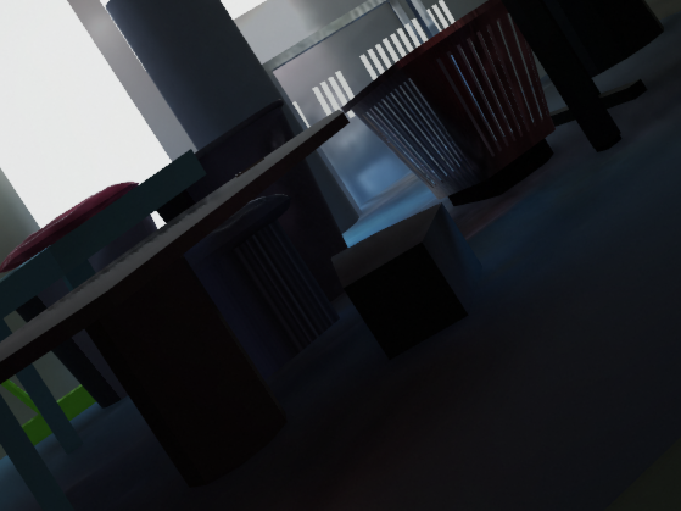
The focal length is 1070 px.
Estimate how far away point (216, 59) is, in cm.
305.3
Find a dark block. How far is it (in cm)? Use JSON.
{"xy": [409, 260], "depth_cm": 152.2}
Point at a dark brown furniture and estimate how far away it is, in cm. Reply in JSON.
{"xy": [191, 421], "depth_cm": 149.9}
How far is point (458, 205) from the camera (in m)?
2.40
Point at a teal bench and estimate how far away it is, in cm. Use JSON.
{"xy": [11, 293], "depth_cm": 168.8}
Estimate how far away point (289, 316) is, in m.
1.97
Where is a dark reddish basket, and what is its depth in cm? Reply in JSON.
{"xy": [431, 59], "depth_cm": 211.3}
